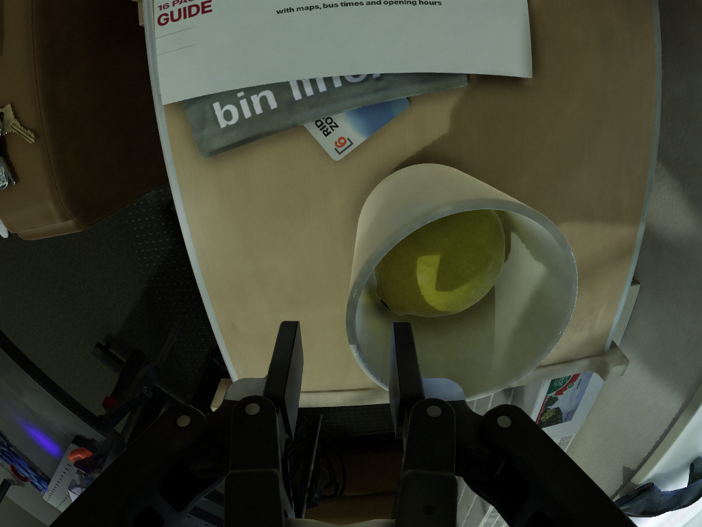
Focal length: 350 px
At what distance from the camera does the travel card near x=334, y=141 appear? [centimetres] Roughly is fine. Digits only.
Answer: 19
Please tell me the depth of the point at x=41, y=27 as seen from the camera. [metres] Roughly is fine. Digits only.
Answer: 0.15
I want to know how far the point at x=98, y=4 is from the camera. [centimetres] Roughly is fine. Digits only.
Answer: 20
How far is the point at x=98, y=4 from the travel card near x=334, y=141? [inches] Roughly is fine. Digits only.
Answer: 11
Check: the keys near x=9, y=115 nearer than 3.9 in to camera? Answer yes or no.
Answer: no
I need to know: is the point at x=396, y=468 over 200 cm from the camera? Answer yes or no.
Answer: no
